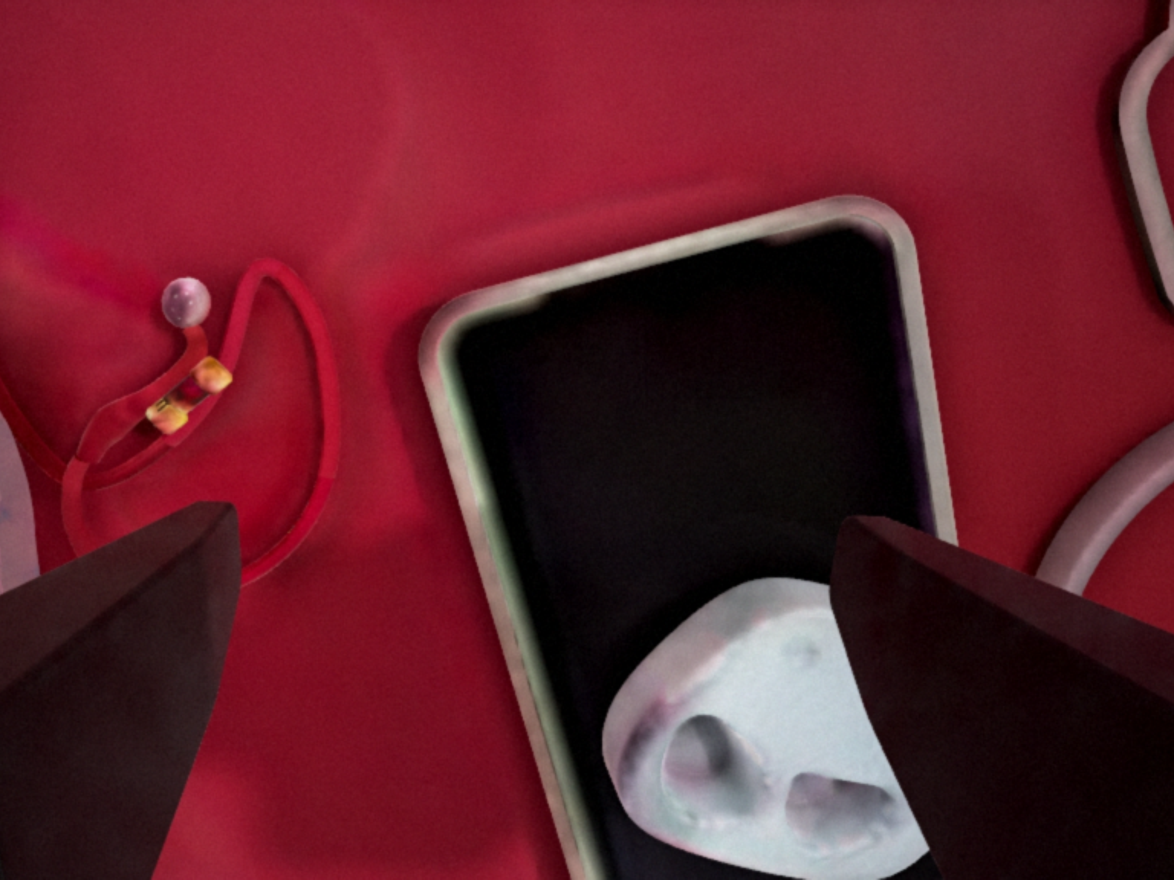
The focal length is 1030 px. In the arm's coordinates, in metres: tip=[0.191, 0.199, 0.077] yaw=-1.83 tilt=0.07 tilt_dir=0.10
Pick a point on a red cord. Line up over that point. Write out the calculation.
Red cord: pixel (181, 405)
Spot straight below the gripper: (518, 404)
Gap right in the picture: about -0.055 m
Gap up in the picture: about -0.001 m
Picture right, in the arm's axes = (cos(yaw), sin(yaw)) = (cos(-1.83), sin(-1.83)) = (-0.256, -0.967)
Picture up, in the arm's axes = (-sin(yaw), cos(yaw)) = (0.967, -0.256)
Move = gap right * picture right + gap up * picture up = -0.055 * (-0.256, -0.967) + (-0.001) * (0.967, -0.256) = (0.013, 0.053) m
New position = tip + move = (0.191, 0.199) + (0.013, 0.053) = (0.204, 0.252) m
Length of the move = sqrt(0.013^2 + 0.053^2) = 0.055 m
Lined up to begin with (within 0.02 m)? 0.055 >= 0.02, so no
